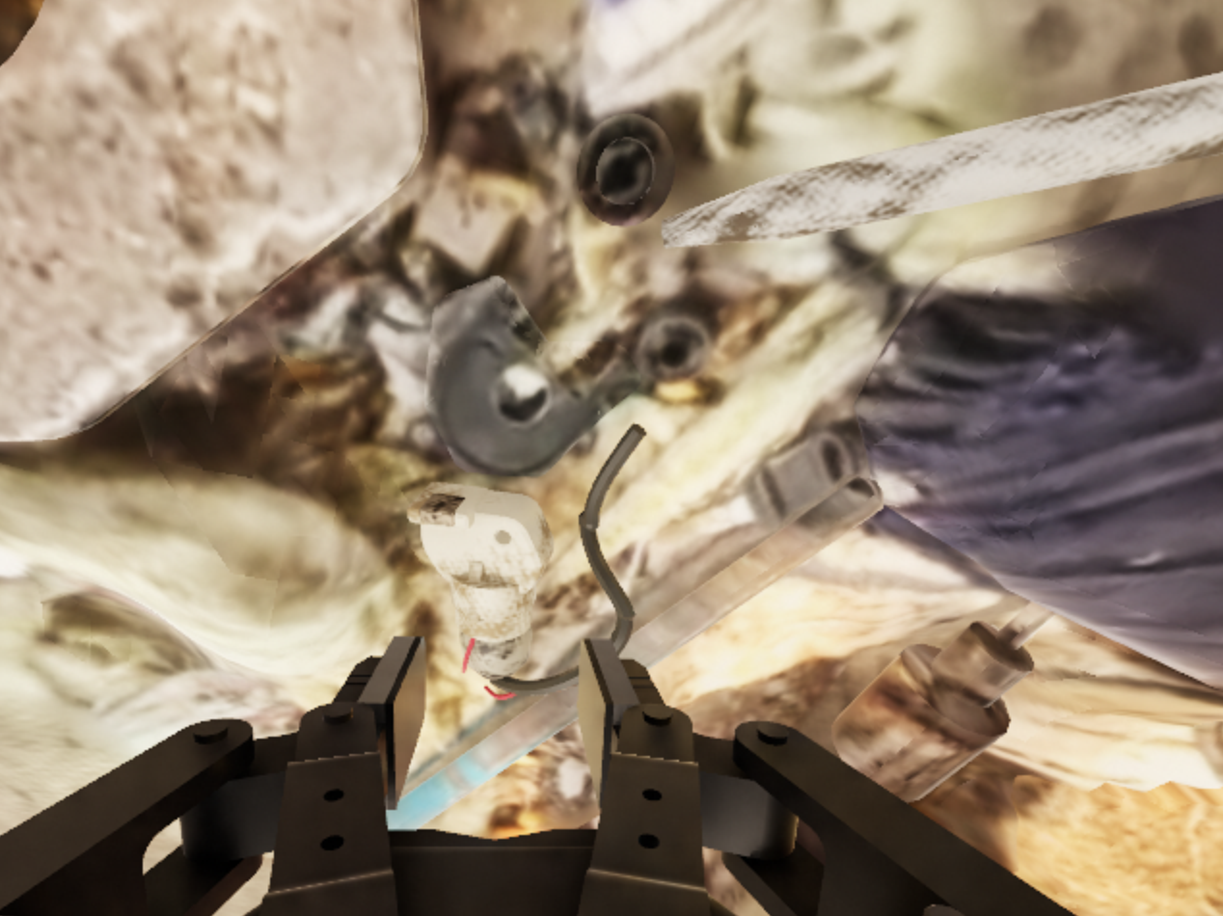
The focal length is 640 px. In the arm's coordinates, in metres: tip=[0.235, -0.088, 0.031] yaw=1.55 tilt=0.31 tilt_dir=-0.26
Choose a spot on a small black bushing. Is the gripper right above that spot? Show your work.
Small black bushing: pixel (625, 143)
Where the gripper would land: (523, 539)
Error right in the picture ~ 0.022 m
Error up in the picture ~ 0.111 m
Picture right, in the arm's axes = (cos(yaw), sin(yaw)) = (cos(1.55), sin(1.55)) = (0.021, 1.000)
Picture up, in the arm's axes = (-sin(yaw), cos(yaw)) = (-1.000, 0.021)
Move = error right * picture right + error up * picture up = 0.022 * (0.021, 1.000) + 0.111 * (-1.000, 0.021) = (-0.111, 0.024) m
New position = tip + move = (0.235, -0.088) + (-0.111, 0.024) = (0.124, -0.064) m
Distance to move = sqrt((-0.111)**2 + 0.024**2) = 0.114 m
Lined up (within 0.02 m)? 0.114 >= 0.02, so no
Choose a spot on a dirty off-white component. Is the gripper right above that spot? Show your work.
Dirty off-white component: pixel (494, 540)
Where the gripper would land: (523, 539)
Error right in the picture ~ -0.010 m
Error up in the picture ~ -0.003 m
Picture right, in the arm's axes = (cos(yaw), sin(yaw)) = (cos(1.55), sin(1.55)) = (0.021, 1.000)
Picture up, in the arm's axes = (-sin(yaw), cos(yaw)) = (-1.000, 0.021)
Move = error right * picture right + error up * picture up = -0.010 * (0.021, 1.000) + (-0.003) * (-1.000, 0.021) = (0.003, -0.010) m
New position = tip + move = (0.235, -0.088) + (0.003, -0.010) = (0.238, -0.098) m
Distance to move = sqrt(0.003**2 + (-0.010)**2) = 0.010 m
Lined up (within 0.02 m)? 0.010 < 0.02, so yes
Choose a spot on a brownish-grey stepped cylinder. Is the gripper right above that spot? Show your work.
Brownish-grey stepped cylinder: pixel (924, 708)
Where the gripper would land: (523, 539)
Error right in the picture ~ 0.151 m
Error up in the picture ~ -0.060 m
Picture right, in the arm's axes = (cos(yaw), sin(yaw)) = (cos(1.55), sin(1.55)) = (0.021, 1.000)
Picture up, in the arm's axes = (-sin(yaw), cos(yaw)) = (-1.000, 0.021)
Move = error right * picture right + error up * picture up = 0.151 * (0.021, 1.000) + (-0.060) * (-1.000, 0.021) = (0.063, 0.150) m
New position = tip + move = (0.235, -0.088) + (0.063, 0.150) = (0.298, 0.062) m
Distance to move = sqrt(0.063**2 + 0.150**2) = 0.163 m
Lined up (within 0.02 m)? 0.163 >= 0.02, so no
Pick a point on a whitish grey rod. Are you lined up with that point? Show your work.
Whitish grey rod: pixel (1054, 147)
Where the gripper would land: (523, 539)
Error right in the picture ~ 0.118 m
Error up in the picture ~ 0.114 m
Picture right, in the arm's axes = (cos(yaw), sin(yaw)) = (cos(1.55), sin(1.55)) = (0.021, 1.000)
Picture up, in the arm's axes = (-sin(yaw), cos(yaw)) = (-1.000, 0.021)
Move = error right * picture right + error up * picture up = 0.118 * (0.021, 1.000) + 0.114 * (-1.000, 0.021) = (-0.112, 0.120) m
New position = tip + move = (0.235, -0.088) + (-0.112, 0.120) = (0.123, 0.032) m
Distance to move = sqrt((-0.112)**2 + 0.120**2) = 0.164 m
Lined up (within 0.02 m)? 0.164 >= 0.02, so no
